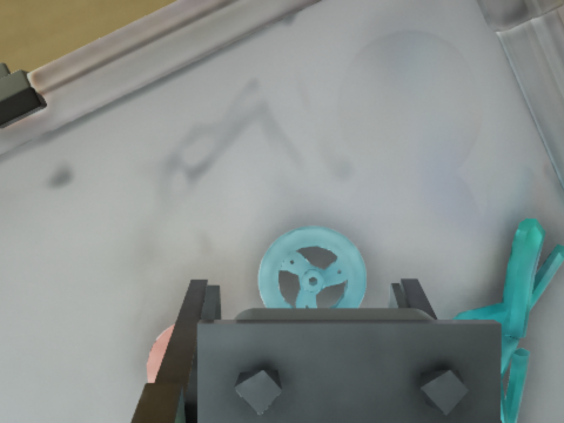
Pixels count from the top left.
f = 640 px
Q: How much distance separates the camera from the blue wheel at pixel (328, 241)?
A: 17.8 centimeters
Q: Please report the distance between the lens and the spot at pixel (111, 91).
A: 17.6 centimeters
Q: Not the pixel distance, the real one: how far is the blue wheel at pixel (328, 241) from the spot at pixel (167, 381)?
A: 7.0 centimeters
